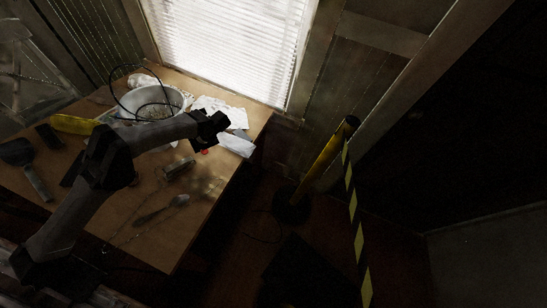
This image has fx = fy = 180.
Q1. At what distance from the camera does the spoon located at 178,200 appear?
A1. Somewhere near 26.2 inches.

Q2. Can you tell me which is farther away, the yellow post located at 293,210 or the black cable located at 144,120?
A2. The yellow post, I'd say.

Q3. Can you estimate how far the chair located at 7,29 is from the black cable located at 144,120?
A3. Best guess: 43.1 inches.

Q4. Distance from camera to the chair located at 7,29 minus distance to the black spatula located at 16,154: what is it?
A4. The chair located at 7,29 is 10.1 inches farther back.

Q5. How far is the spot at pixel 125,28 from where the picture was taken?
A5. Estimated at 44.2 inches.

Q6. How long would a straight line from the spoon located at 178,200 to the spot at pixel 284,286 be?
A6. Roughly 37.2 inches.

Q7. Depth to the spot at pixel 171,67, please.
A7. That's 48.2 inches.

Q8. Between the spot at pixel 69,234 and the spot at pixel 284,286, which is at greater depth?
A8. It's the spot at pixel 284,286.

